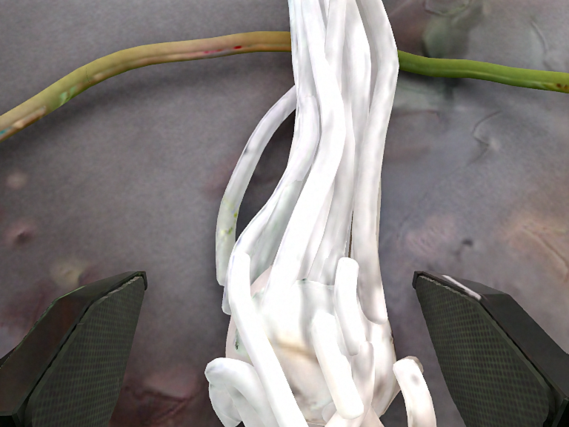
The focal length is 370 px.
Work out whether the yellow-green stem seen at <250, 44> or pixel <78, 358> is the more distant one.
the yellow-green stem seen at <250, 44>
between pixel <5, 118> and pixel <530, 333> which is further from camera
pixel <5, 118>
What depth would a depth sensor at the camera report for pixel <389, 396>?
0.086 m
how much deeper in the frame is pixel <299, 39> than pixel <372, 419>
0.051 m
Give me the depth of pixel <279, 360>.
0.083 m
how far the yellow-green stem seen at <250, 44> from pixel <530, 333>
0.124 m
I want to know how far pixel <78, 358> is from pixel <372, 419>.
0.058 m
